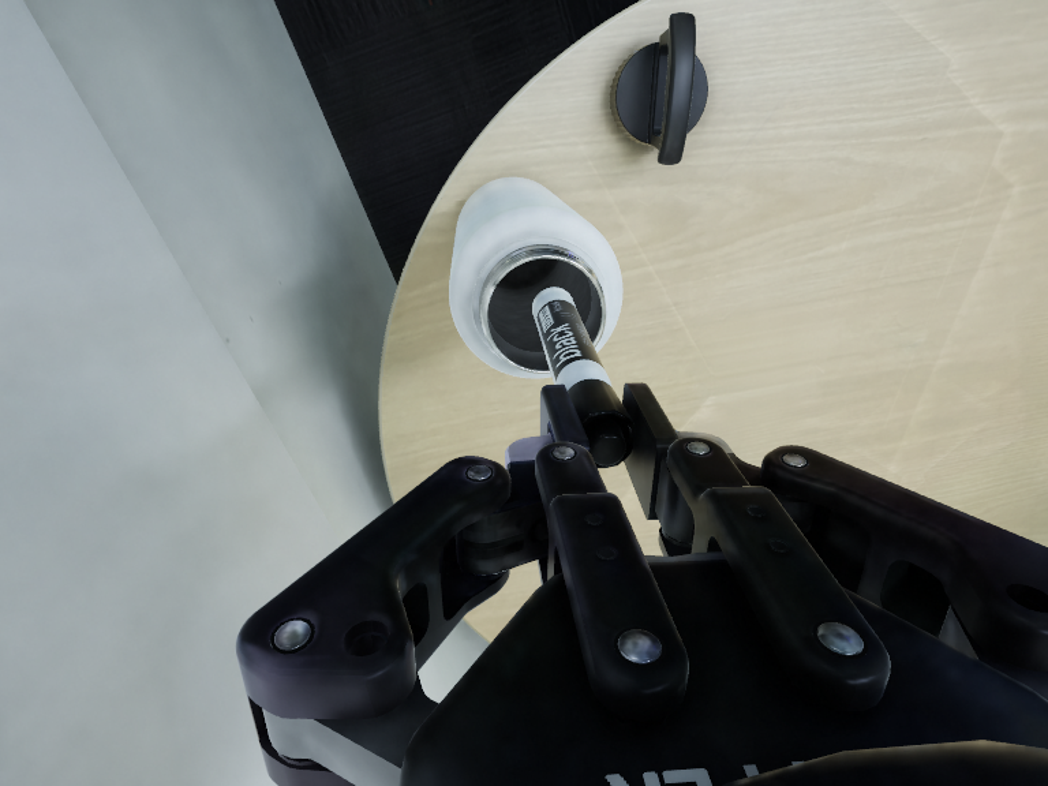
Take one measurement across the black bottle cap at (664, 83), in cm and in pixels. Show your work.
True span ≈ 6.9 cm
Edge pixels: (621, 64), (706, 103)
Apparent span = √((706 − 621)² + (103 − 64)²) = 94 px
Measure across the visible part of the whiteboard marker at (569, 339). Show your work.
True span ≈ 1.7 cm
Edge pixels: (544, 352), (587, 332)
Apparent span = √((587 − 544)² + (352 − 332)²) = 47 px
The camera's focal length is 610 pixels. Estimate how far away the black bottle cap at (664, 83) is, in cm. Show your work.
Distance from the camera = focal length × true span ÷ apparent span = 610 × 6.9 ÷ 94 = 44.8 cm
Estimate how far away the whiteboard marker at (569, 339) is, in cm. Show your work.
Distance from the camera = focal length × true span ÷ apparent span = 610 × 1.7 ÷ 47 = 22.1 cm
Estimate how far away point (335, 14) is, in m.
0.99
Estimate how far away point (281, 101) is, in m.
0.81
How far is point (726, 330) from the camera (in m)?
0.54
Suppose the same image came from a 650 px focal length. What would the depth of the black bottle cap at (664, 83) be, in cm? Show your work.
Distance from the camera = focal length × true span ÷ apparent span = 650 × 6.9 ÷ 94 = 47.7 cm
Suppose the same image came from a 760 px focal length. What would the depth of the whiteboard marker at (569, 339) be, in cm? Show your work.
Distance from the camera = focal length × true span ÷ apparent span = 760 × 1.7 ÷ 47 = 27.5 cm
